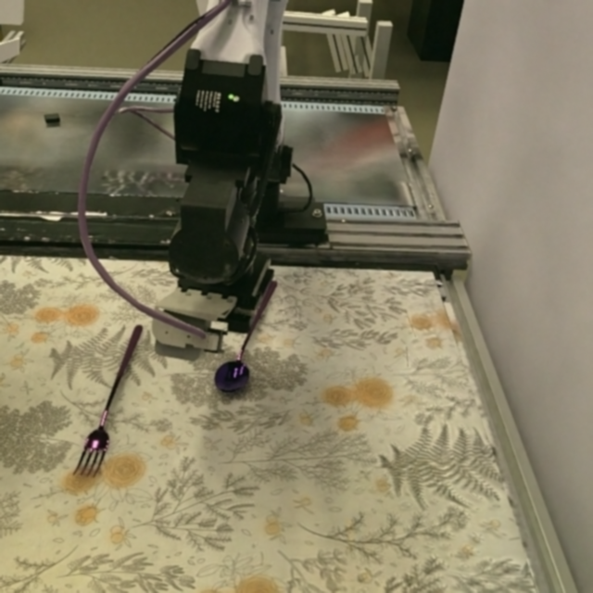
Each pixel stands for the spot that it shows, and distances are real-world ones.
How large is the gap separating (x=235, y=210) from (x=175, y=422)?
26.6 centimetres

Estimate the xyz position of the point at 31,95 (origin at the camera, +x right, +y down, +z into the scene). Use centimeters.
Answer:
(-51.2, -38.8, 127.1)

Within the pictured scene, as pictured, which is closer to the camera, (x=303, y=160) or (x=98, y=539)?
(x=98, y=539)

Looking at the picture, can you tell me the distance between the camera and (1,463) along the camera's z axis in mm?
640

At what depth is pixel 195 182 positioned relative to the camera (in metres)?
0.526

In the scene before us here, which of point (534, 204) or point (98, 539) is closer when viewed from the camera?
point (98, 539)

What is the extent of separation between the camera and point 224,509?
2.029ft

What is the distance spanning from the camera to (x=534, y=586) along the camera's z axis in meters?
0.580

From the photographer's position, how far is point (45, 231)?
3.057ft

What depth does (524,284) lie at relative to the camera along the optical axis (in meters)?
0.778

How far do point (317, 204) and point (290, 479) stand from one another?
0.465m

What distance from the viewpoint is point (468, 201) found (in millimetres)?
986

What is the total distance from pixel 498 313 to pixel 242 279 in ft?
1.287

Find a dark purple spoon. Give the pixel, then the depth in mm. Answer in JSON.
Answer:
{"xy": [231, 382], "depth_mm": 739}

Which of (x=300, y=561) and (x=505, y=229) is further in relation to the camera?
(x=505, y=229)

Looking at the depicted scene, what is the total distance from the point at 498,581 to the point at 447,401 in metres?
0.207

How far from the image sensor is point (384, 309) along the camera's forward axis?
853 mm

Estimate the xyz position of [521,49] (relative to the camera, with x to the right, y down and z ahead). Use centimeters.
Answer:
(27.6, -30.4, 80.7)

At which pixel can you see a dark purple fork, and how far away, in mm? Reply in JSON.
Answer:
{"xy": [100, 435], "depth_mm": 666}
